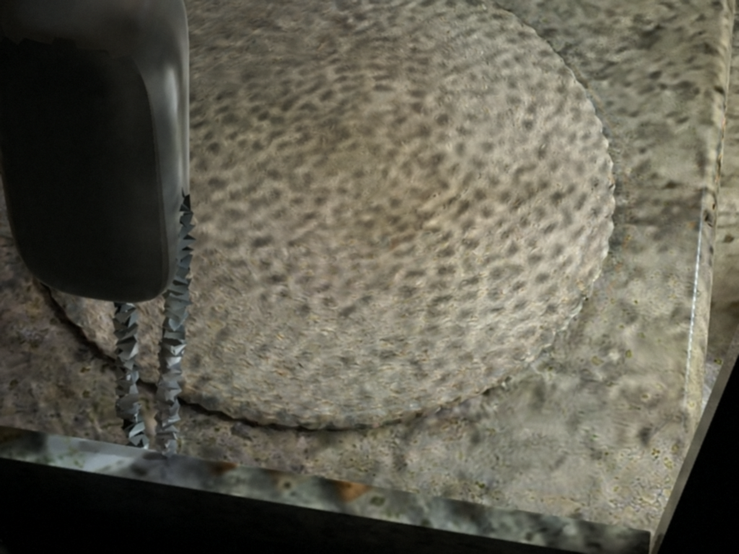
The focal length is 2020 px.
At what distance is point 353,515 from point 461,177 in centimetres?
33.0

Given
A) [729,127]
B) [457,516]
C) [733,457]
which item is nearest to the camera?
[733,457]

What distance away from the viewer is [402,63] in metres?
1.393

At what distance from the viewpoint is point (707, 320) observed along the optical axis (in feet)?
4.261

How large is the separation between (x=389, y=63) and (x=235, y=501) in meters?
0.415

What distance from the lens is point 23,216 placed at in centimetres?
89.2

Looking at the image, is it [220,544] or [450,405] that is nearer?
[220,544]

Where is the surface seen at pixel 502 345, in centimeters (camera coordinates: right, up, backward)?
(8.4, -4.3, -126.4)

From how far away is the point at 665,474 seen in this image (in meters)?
1.223

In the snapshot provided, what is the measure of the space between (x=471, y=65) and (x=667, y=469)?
1.091ft

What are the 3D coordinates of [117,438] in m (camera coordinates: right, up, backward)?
(-0.152, -0.098, -1.220)

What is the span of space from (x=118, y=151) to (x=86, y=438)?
415 mm

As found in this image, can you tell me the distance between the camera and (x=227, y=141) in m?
1.348

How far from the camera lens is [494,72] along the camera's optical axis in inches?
54.81

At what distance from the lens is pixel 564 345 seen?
1273 millimetres

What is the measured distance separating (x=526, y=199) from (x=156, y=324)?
0.852ft

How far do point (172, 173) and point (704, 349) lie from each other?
0.523 metres

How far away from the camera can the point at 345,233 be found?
4.293 feet

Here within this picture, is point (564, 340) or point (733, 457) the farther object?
point (564, 340)

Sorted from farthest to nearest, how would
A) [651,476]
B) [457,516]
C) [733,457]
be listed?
[651,476]
[457,516]
[733,457]

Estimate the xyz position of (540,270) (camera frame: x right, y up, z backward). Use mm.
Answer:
(110, 4, -1298)

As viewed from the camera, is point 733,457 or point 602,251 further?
point 602,251

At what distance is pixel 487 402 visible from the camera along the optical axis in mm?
1246
